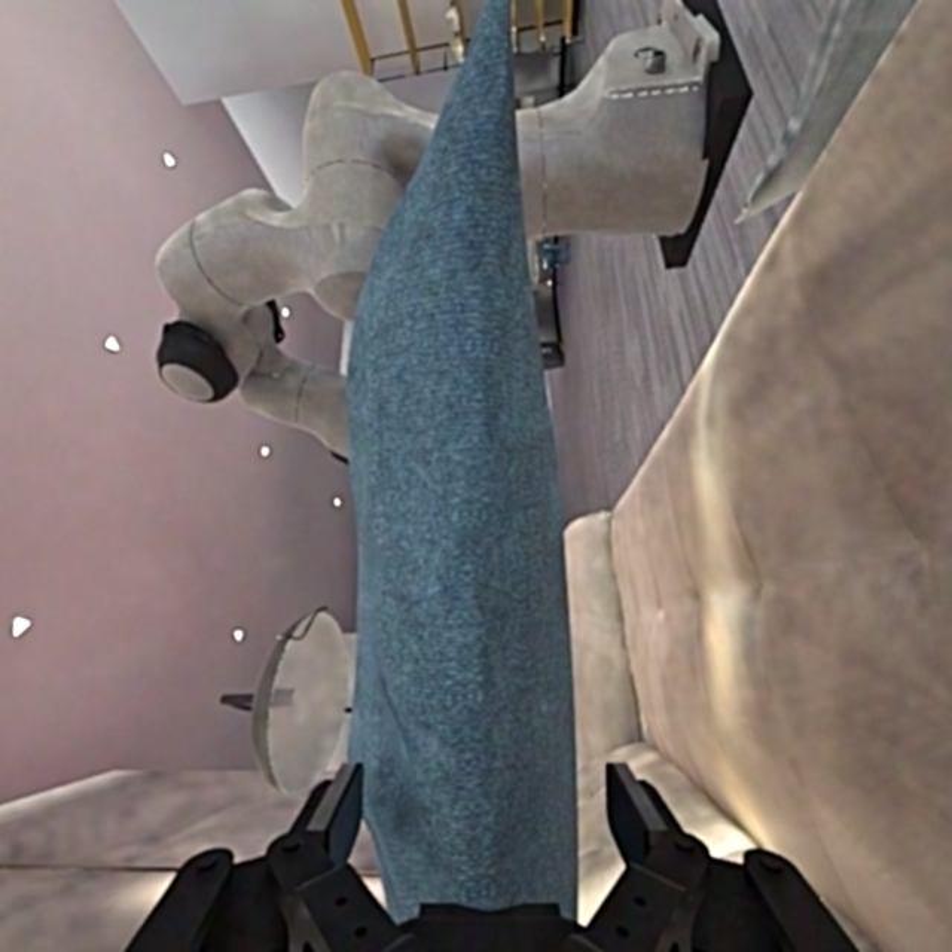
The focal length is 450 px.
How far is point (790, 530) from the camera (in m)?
0.380
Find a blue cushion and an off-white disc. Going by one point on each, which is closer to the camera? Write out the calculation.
Blue cushion: pixel (475, 745), depth ≈ 13.6 cm
Off-white disc: pixel (302, 699), depth ≈ 119.3 cm
Comparison: 13.6 < 119.3
Closer: blue cushion
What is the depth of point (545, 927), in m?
0.094
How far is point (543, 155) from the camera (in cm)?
41.0
